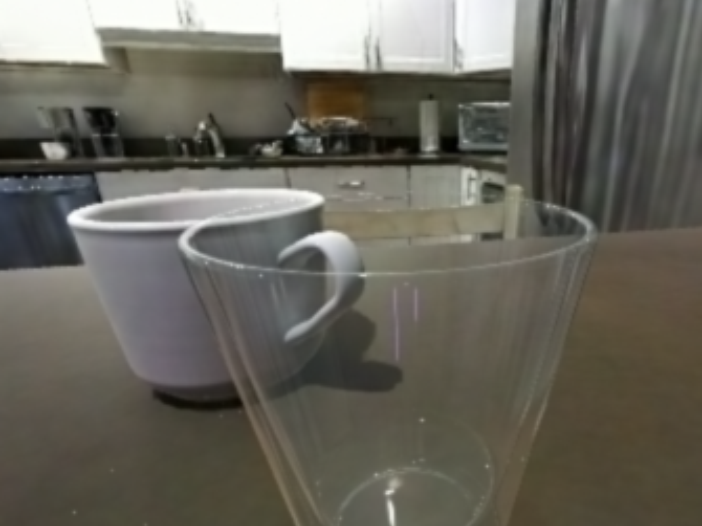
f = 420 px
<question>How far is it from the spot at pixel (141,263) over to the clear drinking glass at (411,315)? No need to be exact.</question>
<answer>Best guess: 12 centimeters.</answer>
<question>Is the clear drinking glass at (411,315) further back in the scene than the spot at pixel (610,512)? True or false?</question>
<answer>false</answer>
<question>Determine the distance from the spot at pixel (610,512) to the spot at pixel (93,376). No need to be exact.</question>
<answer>Looks like 21 centimeters.</answer>
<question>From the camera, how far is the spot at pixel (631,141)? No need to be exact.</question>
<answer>Its depth is about 63 centimeters.</answer>
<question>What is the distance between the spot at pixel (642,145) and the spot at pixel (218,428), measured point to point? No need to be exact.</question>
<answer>74 centimeters</answer>
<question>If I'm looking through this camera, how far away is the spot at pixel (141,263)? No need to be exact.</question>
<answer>The depth is 15 centimeters.</answer>
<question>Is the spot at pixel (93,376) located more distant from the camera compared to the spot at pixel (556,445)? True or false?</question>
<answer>true</answer>
